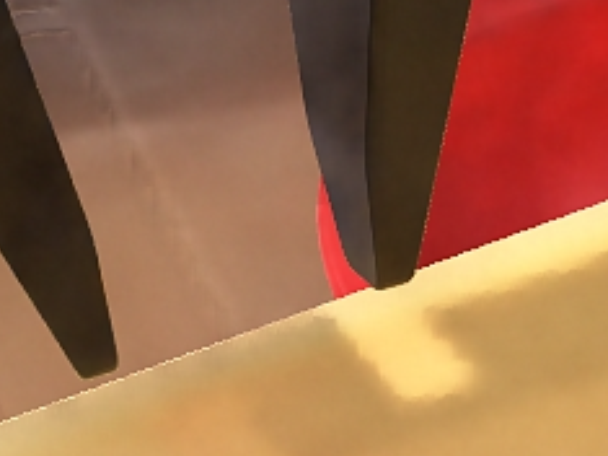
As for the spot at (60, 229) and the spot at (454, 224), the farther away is the spot at (454, 224).
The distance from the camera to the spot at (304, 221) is 953 mm.
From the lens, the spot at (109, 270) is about 934 mm away.
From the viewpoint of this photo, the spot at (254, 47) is 1054 mm away.
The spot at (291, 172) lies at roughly 980 mm from the camera.
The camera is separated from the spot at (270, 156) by 989 mm.
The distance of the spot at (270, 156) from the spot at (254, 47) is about 90 mm.
